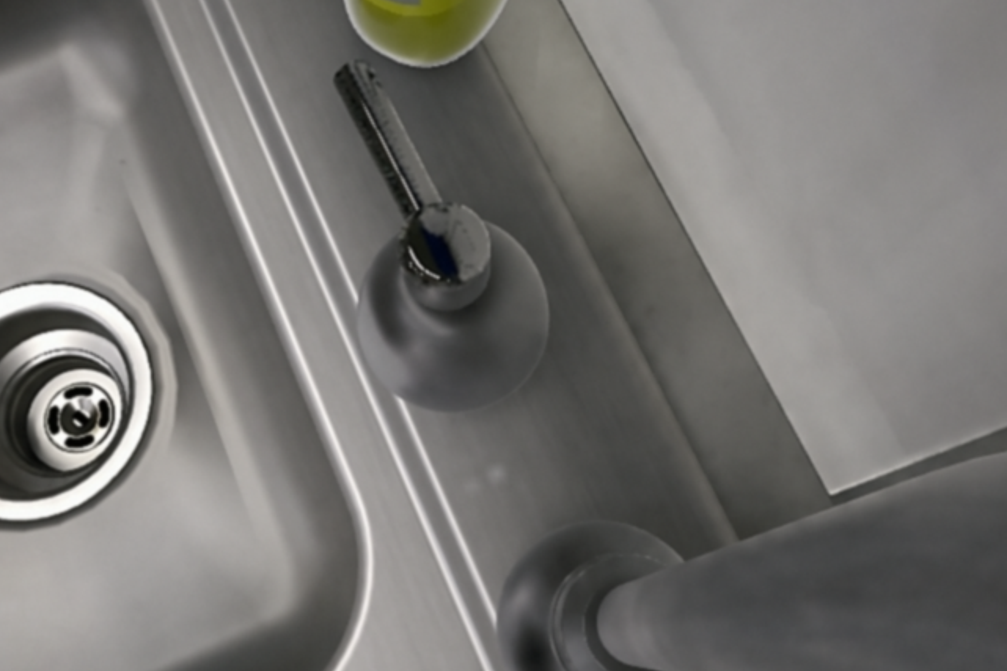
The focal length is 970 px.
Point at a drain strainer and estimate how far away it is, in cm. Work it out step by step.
Position in the image: (87, 403)
Opposite edges: (43, 417), (114, 417)
Size in the image = 114 - 43 = 71 px
Actual size ≈ 3.7 cm
Depth = focal length × actual size / size in the image = 970 × 3.7 / 71 = 50.5 cm
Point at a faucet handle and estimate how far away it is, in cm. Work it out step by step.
Position in the image: (448, 274)
Opposite edges: (389, 99), (463, 306)
Size in the image = √((463 - 389)² + (306 - 99)²) = 220 px
Actual size ≈ 5.9 cm
Depth = focal length × actual size / size in the image = 970 × 5.9 / 220 = 26.0 cm
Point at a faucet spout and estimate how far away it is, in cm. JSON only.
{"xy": [918, 564], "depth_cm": 5.5}
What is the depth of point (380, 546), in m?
0.294
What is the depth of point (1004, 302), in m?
0.172
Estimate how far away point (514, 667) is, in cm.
25.7
